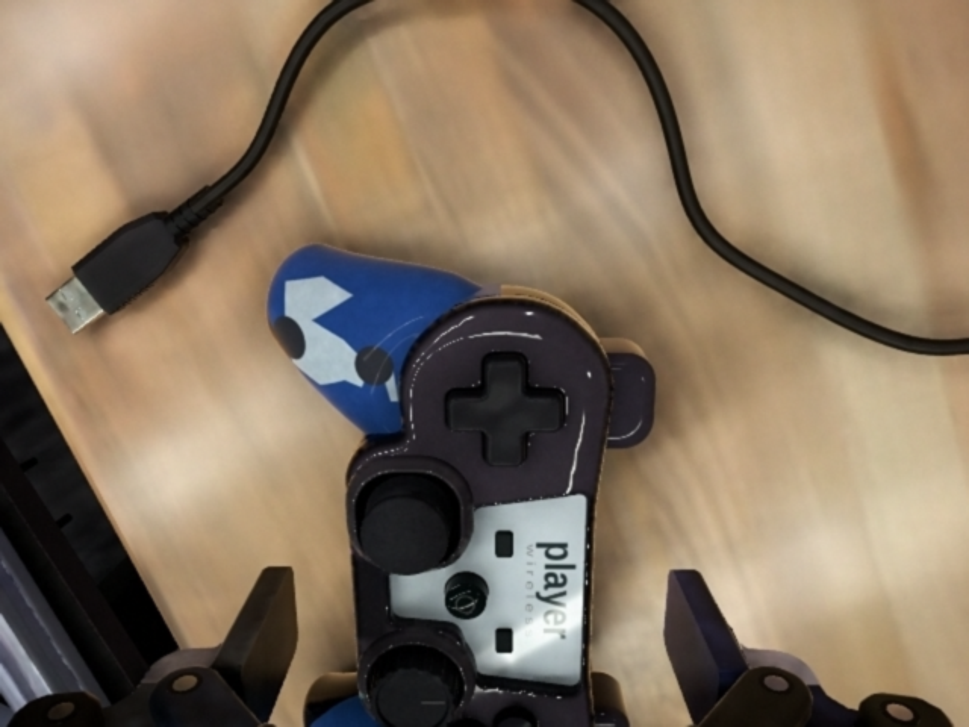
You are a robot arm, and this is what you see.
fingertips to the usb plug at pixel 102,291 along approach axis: 33 mm
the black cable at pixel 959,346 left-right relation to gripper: right
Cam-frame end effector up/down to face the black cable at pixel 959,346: up
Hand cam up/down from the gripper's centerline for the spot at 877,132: up
